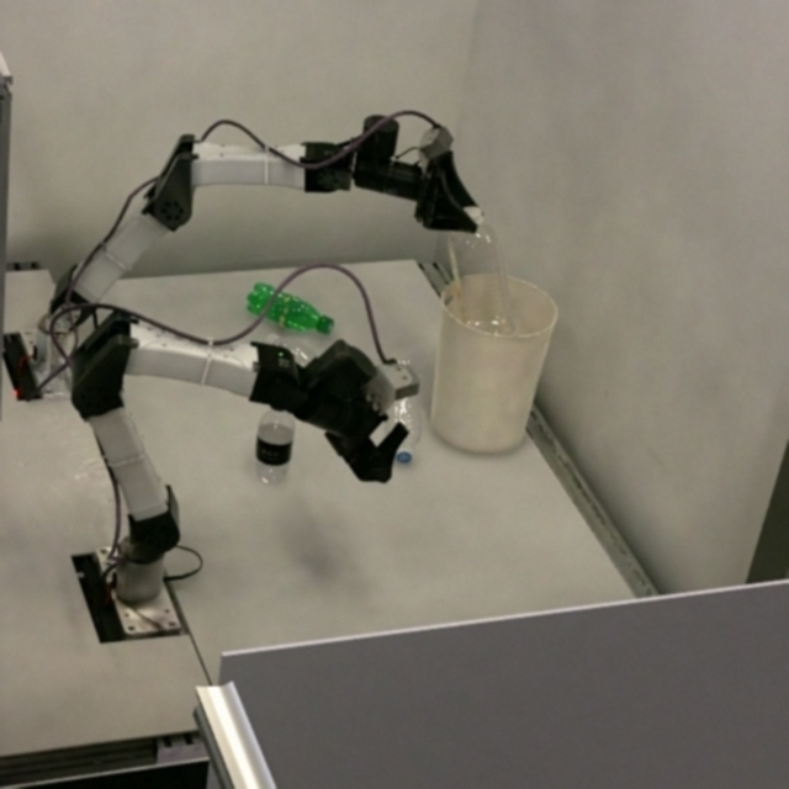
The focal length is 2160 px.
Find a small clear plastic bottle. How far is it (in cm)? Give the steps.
Location: (268, 440)
Edges: (255, 443), (292, 448)
Size in the image = √((292 − 255)² + (448 − 443)²) = 37 px
Physical size ≈ 5.9 cm
Distance from the camera = focal length × physical size ÷ size in the image = 2160 × 5.9 ÷ 37 = 344.4 cm
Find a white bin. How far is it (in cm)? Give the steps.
Location: (482, 364)
Edges: (436, 360), (542, 369)
Size in the image = √((542 − 436)² + (369 − 360)²) = 106 px
Physical size ≈ 17.5 cm
Distance from the camera = focal length × physical size ÷ size in the image = 2160 × 17.5 ÷ 106 = 356.6 cm
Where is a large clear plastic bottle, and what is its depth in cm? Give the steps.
Location: (488, 289)
Edges: (455, 282), (506, 274)
Size in the image = √((506 − 455)² + (282 − 274)²) = 52 px
Physical size ≈ 8.5 cm
Distance from the camera = focal length × physical size ÷ size in the image = 2160 × 8.5 ÷ 52 = 353.1 cm
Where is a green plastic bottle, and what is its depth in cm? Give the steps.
Location: (284, 308)
Edges: (289, 330), (302, 300)
Size in the image = √((302 − 289)² + (330 − 300)²) = 33 px
Physical size ≈ 5.8 cm
Distance from the camera = focal length × physical size ÷ size in the image = 2160 × 5.8 ÷ 33 = 379.6 cm
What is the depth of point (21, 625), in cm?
309.0
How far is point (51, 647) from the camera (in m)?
3.059
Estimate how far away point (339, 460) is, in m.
3.536
